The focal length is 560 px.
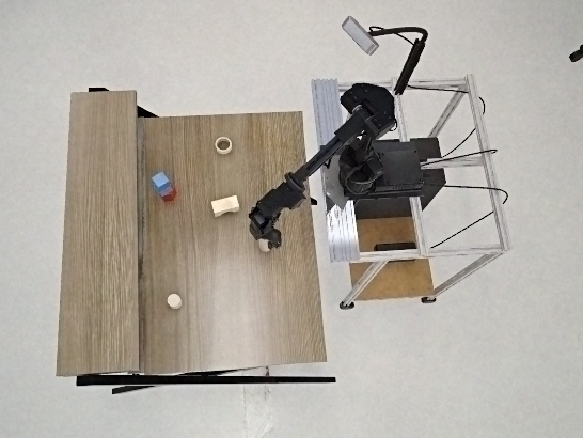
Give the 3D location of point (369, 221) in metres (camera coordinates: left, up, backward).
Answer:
(-0.275, -0.009, -1.960)

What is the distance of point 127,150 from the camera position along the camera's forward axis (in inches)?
49.32

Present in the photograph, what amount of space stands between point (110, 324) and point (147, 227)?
284 millimetres

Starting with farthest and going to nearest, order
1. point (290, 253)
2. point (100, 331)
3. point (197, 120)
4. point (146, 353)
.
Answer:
point (197, 120) → point (290, 253) → point (146, 353) → point (100, 331)

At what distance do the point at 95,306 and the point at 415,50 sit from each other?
0.91 meters

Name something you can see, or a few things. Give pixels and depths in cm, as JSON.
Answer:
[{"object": "wooden bridge block", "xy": [219, 205], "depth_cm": 133.1}]

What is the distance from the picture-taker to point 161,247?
4.325ft

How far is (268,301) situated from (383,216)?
776 millimetres

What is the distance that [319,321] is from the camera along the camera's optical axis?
128.6 centimetres

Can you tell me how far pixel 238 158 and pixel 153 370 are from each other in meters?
0.54

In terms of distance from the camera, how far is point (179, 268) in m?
1.30

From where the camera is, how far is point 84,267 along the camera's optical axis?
1.16m

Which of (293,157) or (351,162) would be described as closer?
(351,162)

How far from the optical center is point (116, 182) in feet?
4.02

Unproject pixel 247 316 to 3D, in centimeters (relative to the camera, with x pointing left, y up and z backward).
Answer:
(10.1, -22.3, -127.8)

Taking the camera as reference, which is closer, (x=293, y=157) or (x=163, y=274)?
(x=163, y=274)

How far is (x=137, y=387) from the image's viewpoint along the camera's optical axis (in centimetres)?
173.5

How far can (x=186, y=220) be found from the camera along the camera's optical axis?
134.4 centimetres
